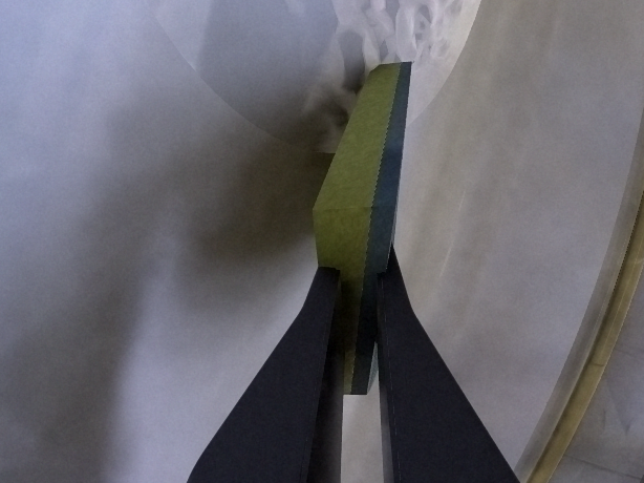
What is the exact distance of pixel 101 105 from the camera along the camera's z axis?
8.7cm

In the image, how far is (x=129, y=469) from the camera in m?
0.129

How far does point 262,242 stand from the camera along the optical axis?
0.156m

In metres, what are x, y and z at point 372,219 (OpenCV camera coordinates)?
(0.011, -0.005, 0.091)

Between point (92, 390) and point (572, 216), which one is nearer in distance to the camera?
point (92, 390)

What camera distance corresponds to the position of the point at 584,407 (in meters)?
0.303

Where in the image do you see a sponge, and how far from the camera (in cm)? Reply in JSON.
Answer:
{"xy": [362, 152], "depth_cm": 11.1}

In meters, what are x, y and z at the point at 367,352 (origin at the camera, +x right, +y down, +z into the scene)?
(0.012, 0.030, 0.115)

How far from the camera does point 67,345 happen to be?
98mm

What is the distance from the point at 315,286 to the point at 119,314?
5.8 centimetres

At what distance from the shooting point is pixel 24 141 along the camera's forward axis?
74 millimetres

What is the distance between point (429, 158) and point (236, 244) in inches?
6.63

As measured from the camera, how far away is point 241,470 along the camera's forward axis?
0.219ft

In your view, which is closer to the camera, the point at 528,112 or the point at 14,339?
the point at 14,339

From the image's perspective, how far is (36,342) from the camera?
9.0 centimetres

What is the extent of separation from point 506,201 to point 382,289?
9.36 inches

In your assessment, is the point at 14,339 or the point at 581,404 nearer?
the point at 14,339

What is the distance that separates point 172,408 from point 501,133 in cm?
27.8
